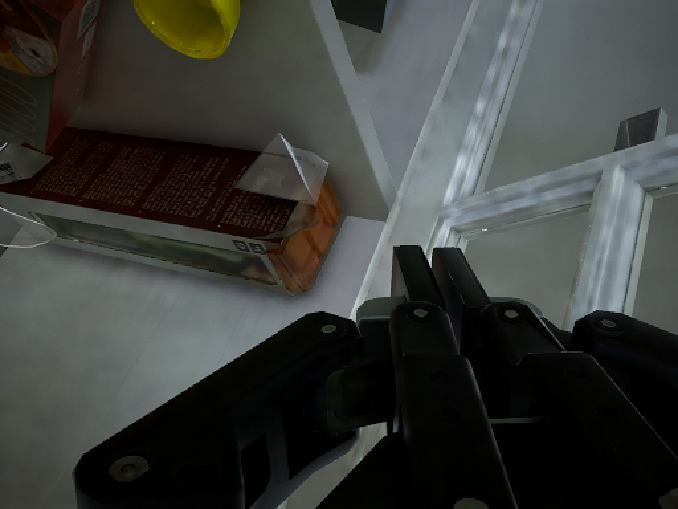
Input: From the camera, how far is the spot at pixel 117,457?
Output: I'd estimate 86 millimetres.
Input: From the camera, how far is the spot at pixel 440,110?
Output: I'd estimate 524 millimetres.
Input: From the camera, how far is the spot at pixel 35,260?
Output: I'd estimate 623 millimetres.
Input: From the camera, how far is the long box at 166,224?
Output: I'd estimate 479 millimetres.
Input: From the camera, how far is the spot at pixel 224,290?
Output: I'd estimate 537 millimetres.
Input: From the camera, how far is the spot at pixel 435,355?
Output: I'd estimate 104 millimetres.
